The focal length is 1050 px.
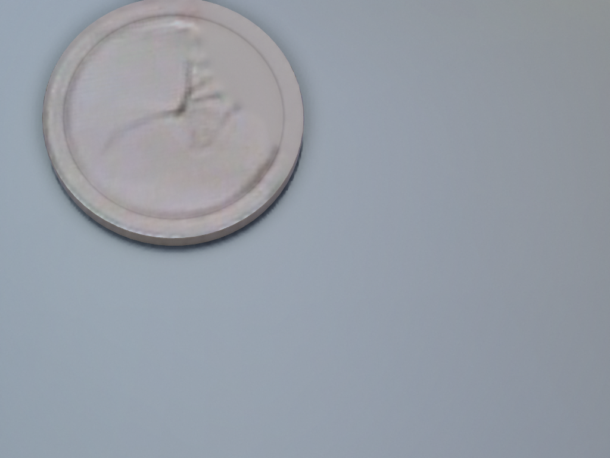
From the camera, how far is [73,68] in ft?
1.043

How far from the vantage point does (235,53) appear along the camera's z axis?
325 millimetres

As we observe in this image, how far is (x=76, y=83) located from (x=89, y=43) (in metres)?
0.014

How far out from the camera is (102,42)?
322 millimetres

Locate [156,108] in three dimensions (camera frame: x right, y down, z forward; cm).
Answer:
(-4.5, -3.6, 31.8)

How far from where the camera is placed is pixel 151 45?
1.061 ft

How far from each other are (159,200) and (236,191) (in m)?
0.023

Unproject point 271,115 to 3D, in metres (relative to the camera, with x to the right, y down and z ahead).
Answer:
(-0.010, -0.035, 0.320)

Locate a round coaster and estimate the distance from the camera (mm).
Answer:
(137, 129), 315 mm

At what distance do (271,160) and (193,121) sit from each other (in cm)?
2.6

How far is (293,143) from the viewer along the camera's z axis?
1.042 ft

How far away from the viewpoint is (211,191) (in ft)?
1.024

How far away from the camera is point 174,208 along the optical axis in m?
0.309

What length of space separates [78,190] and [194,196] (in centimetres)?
3.4

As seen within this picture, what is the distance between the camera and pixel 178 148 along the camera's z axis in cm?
31.5
